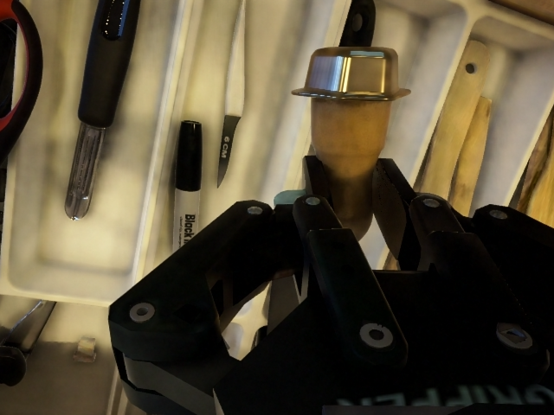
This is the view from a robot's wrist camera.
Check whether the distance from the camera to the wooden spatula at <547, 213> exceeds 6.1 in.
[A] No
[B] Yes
B
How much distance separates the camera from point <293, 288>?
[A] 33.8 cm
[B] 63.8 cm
A
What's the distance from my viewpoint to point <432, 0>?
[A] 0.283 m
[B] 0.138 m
A
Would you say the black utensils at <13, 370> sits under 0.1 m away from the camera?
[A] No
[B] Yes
A
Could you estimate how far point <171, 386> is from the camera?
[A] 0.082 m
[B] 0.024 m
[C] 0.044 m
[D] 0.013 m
A
